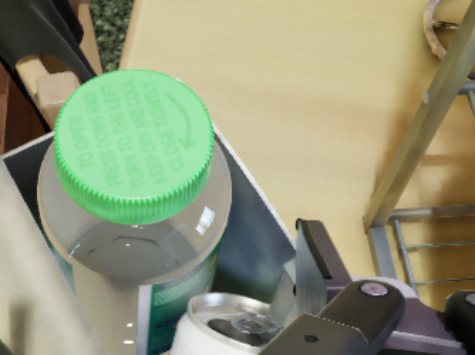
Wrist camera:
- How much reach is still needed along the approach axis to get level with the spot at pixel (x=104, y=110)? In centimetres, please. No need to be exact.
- 9 centimetres.
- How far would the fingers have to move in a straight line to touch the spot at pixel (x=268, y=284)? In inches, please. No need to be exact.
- The spot at pixel (x=268, y=284) is 7 inches away.
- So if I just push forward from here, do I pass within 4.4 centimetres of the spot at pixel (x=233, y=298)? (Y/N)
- N.
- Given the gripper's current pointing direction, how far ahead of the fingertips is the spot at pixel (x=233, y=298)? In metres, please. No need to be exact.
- That'd be 0.14 metres.
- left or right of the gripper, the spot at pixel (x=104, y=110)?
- Hmm, left.
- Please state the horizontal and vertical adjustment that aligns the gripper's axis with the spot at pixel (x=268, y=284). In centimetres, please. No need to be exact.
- It's 6 centimetres to the right and 8 centimetres down in the gripper's frame.
